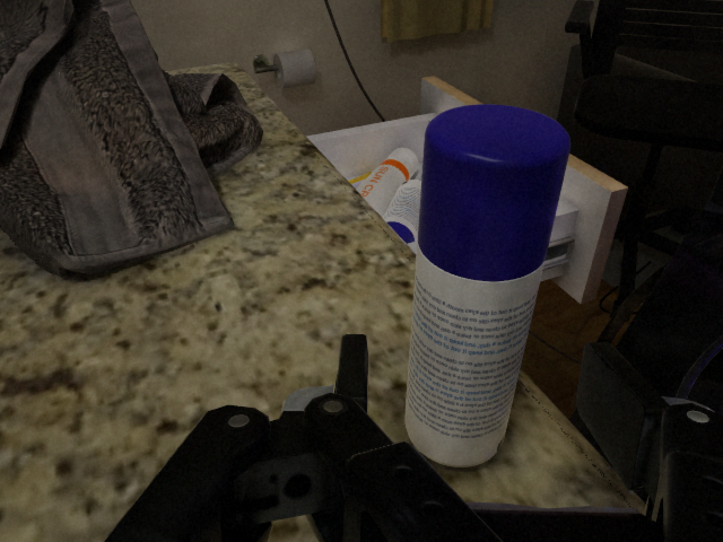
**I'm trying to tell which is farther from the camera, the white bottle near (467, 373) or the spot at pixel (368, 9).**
The spot at pixel (368, 9) lies farther out.

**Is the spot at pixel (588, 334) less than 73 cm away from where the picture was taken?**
nope

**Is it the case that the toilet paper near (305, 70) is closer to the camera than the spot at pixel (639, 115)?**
nope

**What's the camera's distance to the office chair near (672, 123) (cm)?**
Estimated at 133.2 cm.

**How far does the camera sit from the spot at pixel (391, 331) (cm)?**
Looks like 26.3 cm.

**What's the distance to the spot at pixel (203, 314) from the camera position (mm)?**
About 274 mm from the camera.

